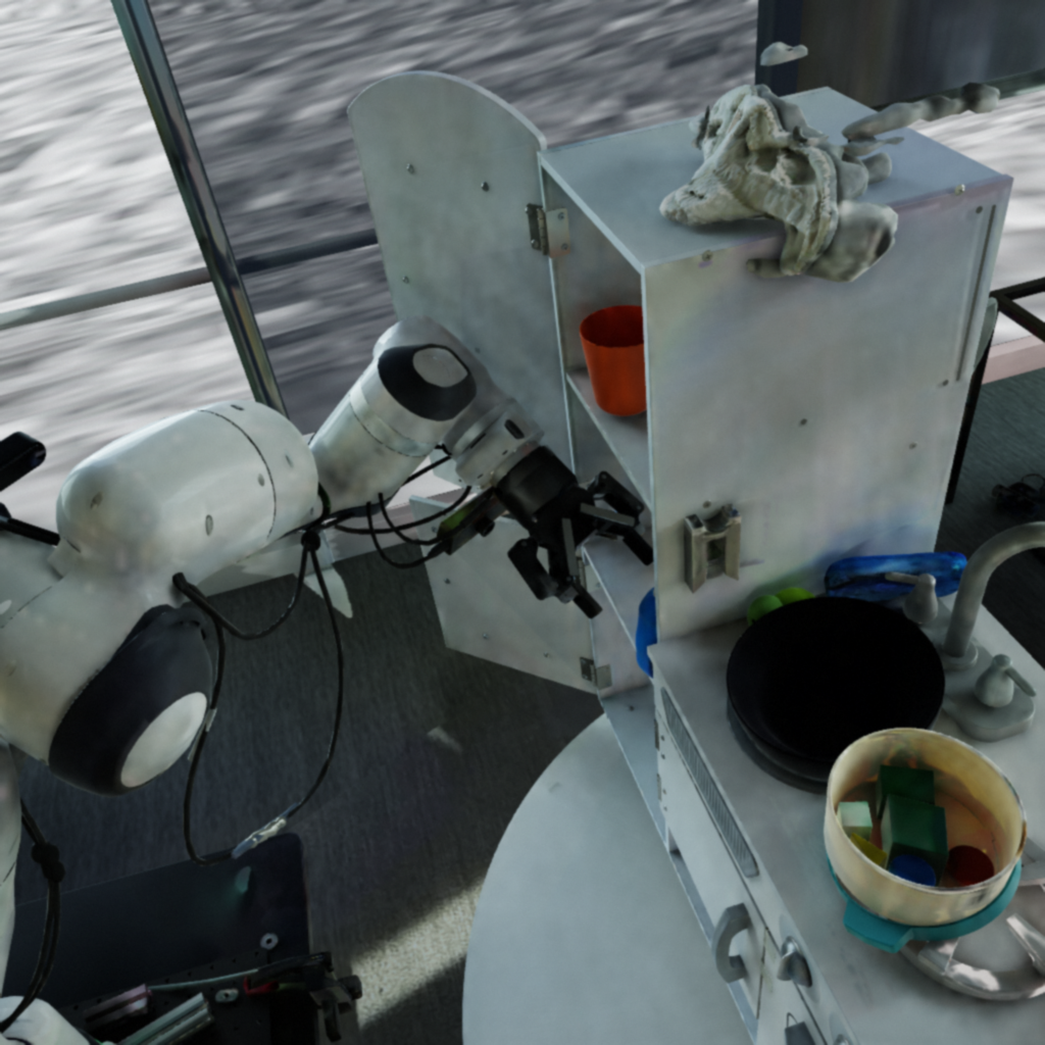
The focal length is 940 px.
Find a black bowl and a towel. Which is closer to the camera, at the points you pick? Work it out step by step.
Black bowl: pixel (834, 646), depth ≈ 83.5 cm
Towel: pixel (779, 175), depth ≈ 63.9 cm
Compare the depths: 63.9 < 83.5
Closer to the camera: towel
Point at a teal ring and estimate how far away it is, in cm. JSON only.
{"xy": [871, 932], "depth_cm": 63.1}
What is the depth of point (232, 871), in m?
1.176
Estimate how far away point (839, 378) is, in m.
0.744
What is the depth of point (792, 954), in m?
0.688
